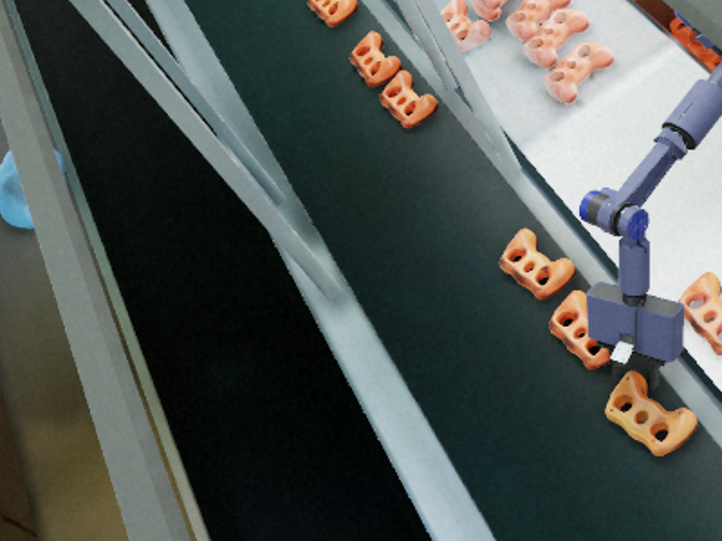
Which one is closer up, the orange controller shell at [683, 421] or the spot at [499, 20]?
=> The orange controller shell at [683, 421]
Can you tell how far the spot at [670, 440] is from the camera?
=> 5.8 ft
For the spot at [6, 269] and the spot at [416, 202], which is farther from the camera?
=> The spot at [6, 269]
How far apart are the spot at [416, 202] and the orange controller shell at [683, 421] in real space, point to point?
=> 2.5 ft
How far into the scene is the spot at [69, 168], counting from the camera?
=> 9.3 ft
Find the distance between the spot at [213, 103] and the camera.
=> 8.9 ft
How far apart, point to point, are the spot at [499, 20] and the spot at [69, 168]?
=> 3.7 ft
